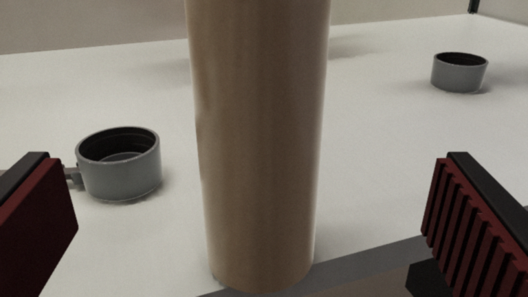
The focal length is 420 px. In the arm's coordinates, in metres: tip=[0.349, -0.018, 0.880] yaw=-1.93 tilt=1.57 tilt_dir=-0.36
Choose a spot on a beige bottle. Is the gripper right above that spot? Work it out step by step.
Beige bottle: pixel (254, 160)
Spot straight below the gripper: below the picture
Offset right in the picture ≈ 0.000 m
Offset up in the picture ≈ 0.045 m
Picture right, in the arm's axes = (cos(yaw), sin(yaw)) = (cos(-1.93), sin(-1.93)) = (-0.352, -0.936)
Picture up, in the arm's axes = (-sin(yaw), cos(yaw)) = (0.936, -0.352)
Move = offset right · picture right + offset up · picture up = 0.000 · (-0.352, -0.936) + 0.045 · (0.936, -0.352) = (0.042, -0.016) m
New position = tip + move = (0.349, -0.018) + (0.042, -0.016) = (0.391, -0.034) m
Length of the move = √(0.042² + (-0.016)²) = 0.045 m
Lined up (within 0.02 m)? 0.045 ≥ 0.02, so no
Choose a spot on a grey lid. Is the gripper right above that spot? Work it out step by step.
Grey lid: pixel (123, 161)
Spot straight below the gripper: below the picture
Offset right in the picture ≈ -0.083 m
Offset up in the picture ≈ 0.124 m
Picture right, in the arm's axes = (cos(yaw), sin(yaw)) = (cos(-1.93), sin(-1.93)) = (-0.352, -0.936)
Picture up, in the arm's axes = (-sin(yaw), cos(yaw)) = (0.936, -0.352)
Move = offset right · picture right + offset up · picture up = -0.083 · (-0.352, -0.936) + 0.124 · (0.936, -0.352) = (0.145, 0.034) m
New position = tip + move = (0.349, -0.018) + (0.145, 0.034) = (0.494, 0.016) m
Length of the move = √(0.145² + 0.034²) = 0.149 m
Lined up (within 0.02 m)? 0.149 ≥ 0.02, so no
